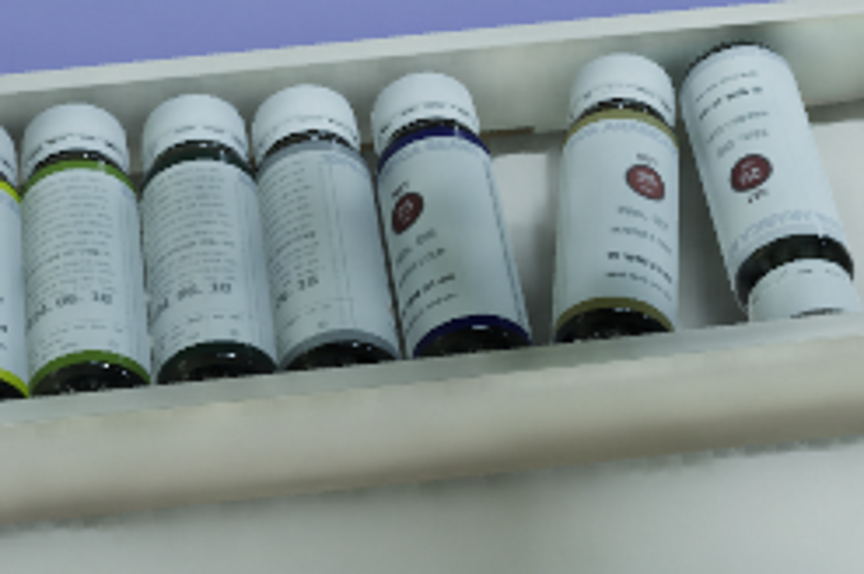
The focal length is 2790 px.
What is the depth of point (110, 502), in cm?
53.1
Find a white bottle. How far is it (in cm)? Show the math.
Location: (725, 85)
Opposite edges: (703, 187), (818, 153)
Size in pixels = sqrt((818 - 703)^2 + (187 - 153)^2) = 120 px
Real size ≈ 2.4 cm
Distance from the camera = focal length * real size / size in pixels = 2790 * 2.4 / 120 = 55.8 cm
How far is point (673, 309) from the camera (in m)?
0.541
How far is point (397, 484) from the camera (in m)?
0.536
